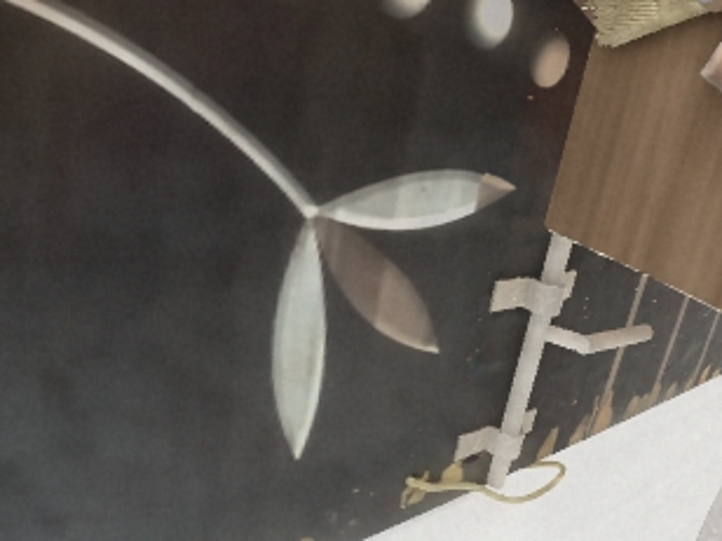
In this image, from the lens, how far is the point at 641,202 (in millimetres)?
292

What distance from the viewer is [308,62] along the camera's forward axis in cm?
33.0

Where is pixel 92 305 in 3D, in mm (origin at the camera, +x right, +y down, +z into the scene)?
(-126, 12, 307)

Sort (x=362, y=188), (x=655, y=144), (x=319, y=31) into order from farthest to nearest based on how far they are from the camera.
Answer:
(x=362, y=188) → (x=319, y=31) → (x=655, y=144)

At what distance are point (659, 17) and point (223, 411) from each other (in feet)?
0.97

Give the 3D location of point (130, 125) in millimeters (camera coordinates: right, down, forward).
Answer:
(-102, -65, 289)

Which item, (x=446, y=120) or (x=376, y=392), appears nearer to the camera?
(x=446, y=120)

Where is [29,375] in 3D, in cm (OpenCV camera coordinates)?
(-15.7, 4.2, 29.6)

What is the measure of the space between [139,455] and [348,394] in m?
0.14

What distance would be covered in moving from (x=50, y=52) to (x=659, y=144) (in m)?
0.26

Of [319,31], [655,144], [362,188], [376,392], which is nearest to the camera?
[655,144]

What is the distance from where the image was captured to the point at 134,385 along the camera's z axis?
0.34 metres

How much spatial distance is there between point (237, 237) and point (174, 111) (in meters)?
0.07

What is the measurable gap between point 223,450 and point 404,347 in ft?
0.45

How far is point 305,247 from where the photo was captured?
372mm

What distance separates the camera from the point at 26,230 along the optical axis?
0.28 m

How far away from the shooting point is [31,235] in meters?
0.28

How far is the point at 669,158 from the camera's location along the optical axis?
279mm

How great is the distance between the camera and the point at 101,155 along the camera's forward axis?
28.6cm

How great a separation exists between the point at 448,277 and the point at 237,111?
0.639 ft

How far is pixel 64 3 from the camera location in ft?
0.82

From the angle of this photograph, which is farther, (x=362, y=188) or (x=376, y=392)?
(x=376, y=392)
